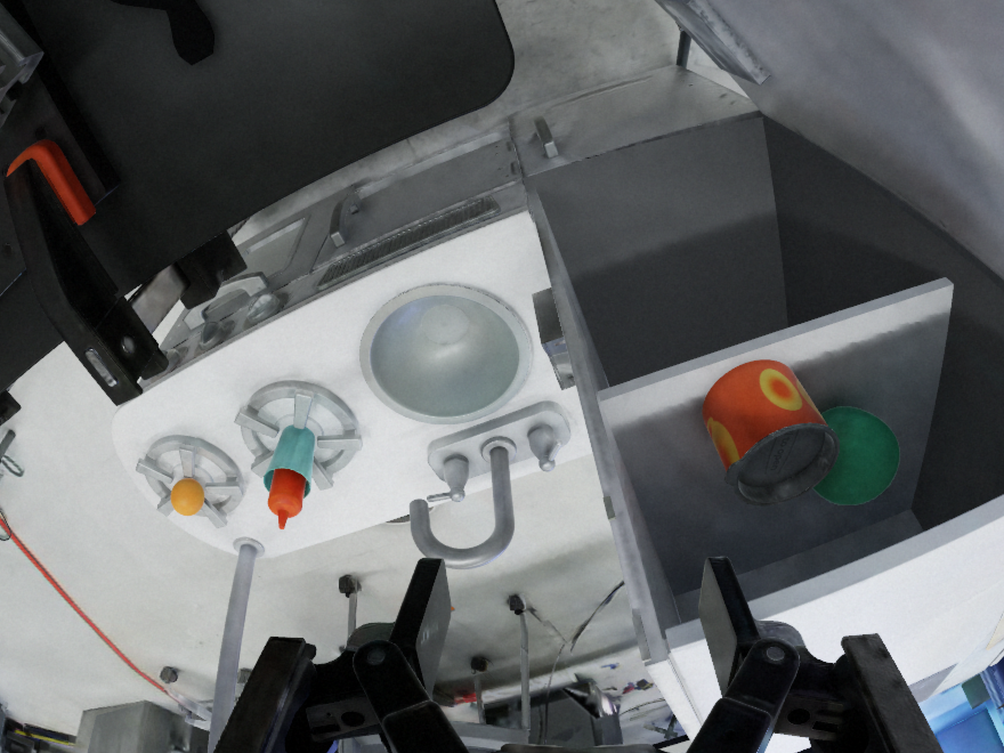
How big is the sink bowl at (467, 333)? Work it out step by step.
Actual span ≈ 16.5 cm
Edge pixels: (359, 354), (530, 354)
Span in pixels = 530 - 359 = 171 px
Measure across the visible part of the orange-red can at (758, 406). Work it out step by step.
Actual span ≈ 6.1 cm
Edge pixels: (707, 429), (803, 387)
Span in pixels = √((803 - 707)² + (429 - 387)²) = 105 px
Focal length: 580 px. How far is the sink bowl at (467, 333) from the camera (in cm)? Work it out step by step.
Depth = focal length × actual span / span in pixels = 580 × 16.5 / 171 = 56.0 cm
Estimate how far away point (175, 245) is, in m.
0.19
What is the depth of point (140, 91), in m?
0.14
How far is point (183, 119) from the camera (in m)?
0.15
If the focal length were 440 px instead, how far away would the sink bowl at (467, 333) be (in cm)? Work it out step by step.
Depth = focal length × actual span / span in pixels = 440 × 16.5 / 171 = 42.5 cm
